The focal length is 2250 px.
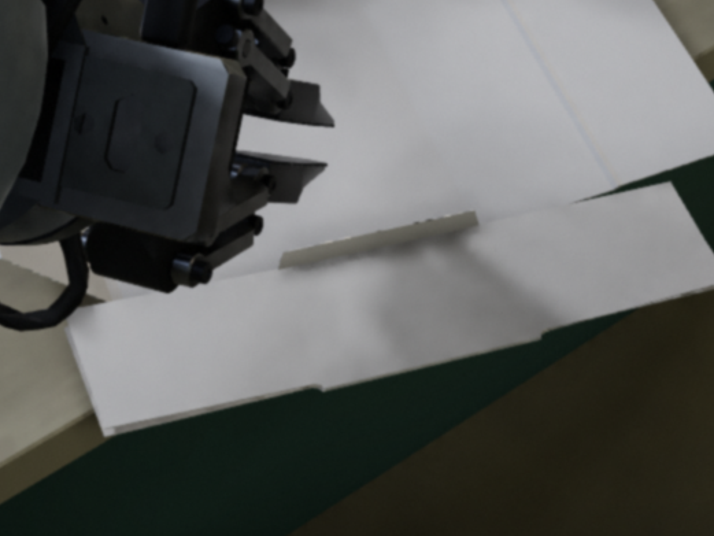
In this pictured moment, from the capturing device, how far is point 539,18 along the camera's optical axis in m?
0.844

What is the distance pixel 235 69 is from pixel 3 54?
67 millimetres

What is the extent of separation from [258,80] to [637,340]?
1.276 m

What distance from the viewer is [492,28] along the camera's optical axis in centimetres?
84.3

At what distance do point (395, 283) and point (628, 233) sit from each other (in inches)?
3.37

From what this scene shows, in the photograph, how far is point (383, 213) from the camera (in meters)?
0.782

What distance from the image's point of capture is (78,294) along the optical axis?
1.977ft

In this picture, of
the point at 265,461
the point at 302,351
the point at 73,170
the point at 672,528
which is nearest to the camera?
the point at 73,170

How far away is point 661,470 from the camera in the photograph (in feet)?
5.922

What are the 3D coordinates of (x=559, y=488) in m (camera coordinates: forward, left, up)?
(1.787, -0.161, -0.176)

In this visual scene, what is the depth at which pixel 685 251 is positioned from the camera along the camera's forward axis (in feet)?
2.531

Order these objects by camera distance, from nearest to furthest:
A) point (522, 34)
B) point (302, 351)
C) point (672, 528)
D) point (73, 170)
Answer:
point (73, 170), point (302, 351), point (522, 34), point (672, 528)

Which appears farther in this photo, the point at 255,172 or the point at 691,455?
the point at 691,455

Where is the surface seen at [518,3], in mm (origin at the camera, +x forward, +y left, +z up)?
(850, -61, 100)

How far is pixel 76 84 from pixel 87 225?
6.8cm

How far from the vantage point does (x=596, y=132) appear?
80.5cm

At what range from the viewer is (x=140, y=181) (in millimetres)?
500

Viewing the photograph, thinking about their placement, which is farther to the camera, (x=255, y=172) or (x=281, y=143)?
(x=281, y=143)

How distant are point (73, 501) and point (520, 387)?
1.582ft

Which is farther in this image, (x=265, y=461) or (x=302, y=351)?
(x=265, y=461)

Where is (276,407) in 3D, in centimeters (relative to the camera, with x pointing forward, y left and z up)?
(161.1, 5.8, -10.0)

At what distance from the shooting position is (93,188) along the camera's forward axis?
1.654ft

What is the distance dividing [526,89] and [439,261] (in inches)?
3.68
